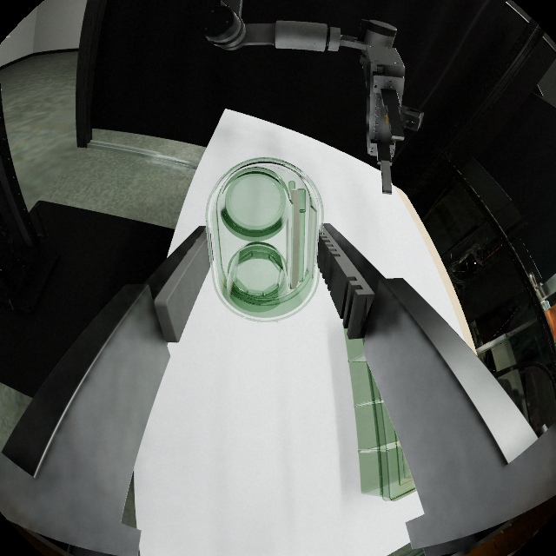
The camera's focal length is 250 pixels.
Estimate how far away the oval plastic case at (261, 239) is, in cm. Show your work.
Physical span ≈ 3.8 cm
Edge pixels: (207, 239), (319, 239)
Span in pixels = 319 − 207 = 112 px
Distance from the camera = focal length × physical span ÷ span in pixels = 250 × 3.8 ÷ 112 = 8.5 cm
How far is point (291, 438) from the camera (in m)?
0.181
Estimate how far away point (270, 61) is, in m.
0.928
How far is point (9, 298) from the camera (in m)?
0.322
